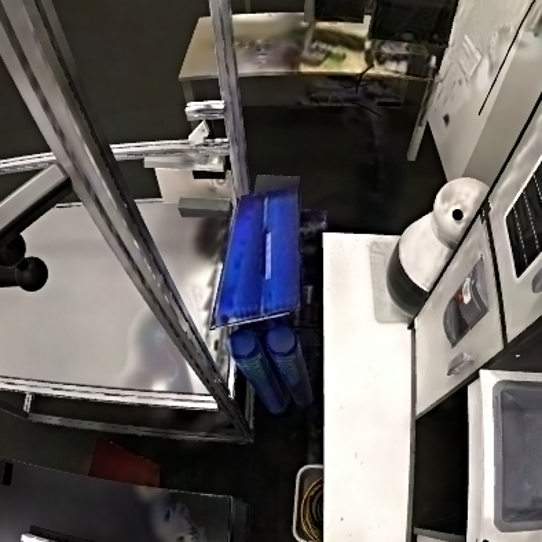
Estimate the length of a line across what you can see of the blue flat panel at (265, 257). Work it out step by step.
Real size ~ 20.2 cm
Edge pixels: (228, 257), (299, 257)
Apparent size = 299 - 228 = 71 px
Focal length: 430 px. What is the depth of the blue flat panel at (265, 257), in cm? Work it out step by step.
Distance = focal length * real size / apparent size = 430 * 20.2 / 71 = 122.3 cm
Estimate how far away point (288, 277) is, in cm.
117.3
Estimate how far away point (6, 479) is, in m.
0.838
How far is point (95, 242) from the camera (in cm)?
145.1
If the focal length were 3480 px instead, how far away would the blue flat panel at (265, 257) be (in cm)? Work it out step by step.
Distance = focal length * real size / apparent size = 3480 * 20.2 / 71 = 990.1 cm
